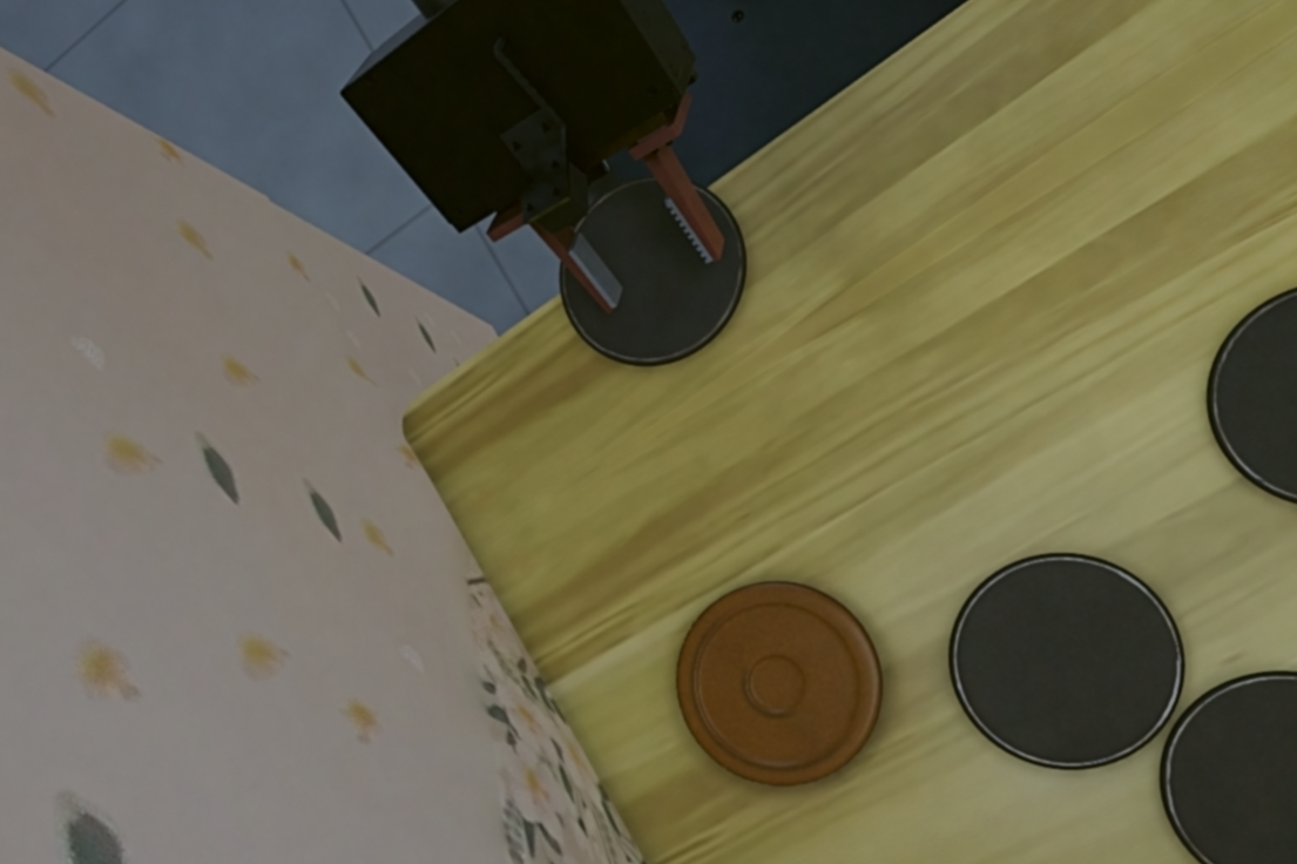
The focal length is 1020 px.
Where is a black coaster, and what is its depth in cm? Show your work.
Pixel: (1046, 662)
Edges: (1066, 553), (1066, 769)
Size in the image = 769 − 553 = 216 px
Real size ≈ 11.1 cm
Depth = focal length × real size / size in the image = 1020 × 11.1 / 216 = 52.4 cm
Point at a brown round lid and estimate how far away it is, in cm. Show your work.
Pixel: (808, 714)
Edges: (676, 683), (882, 683)
Size in the image = 882 − 676 = 206 px
Real size ≈ 11.1 cm
Depth = focal length × real size / size in the image = 1020 × 11.1 / 206 = 55.0 cm
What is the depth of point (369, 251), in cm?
147.8
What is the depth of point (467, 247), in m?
1.434
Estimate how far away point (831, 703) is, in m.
0.548
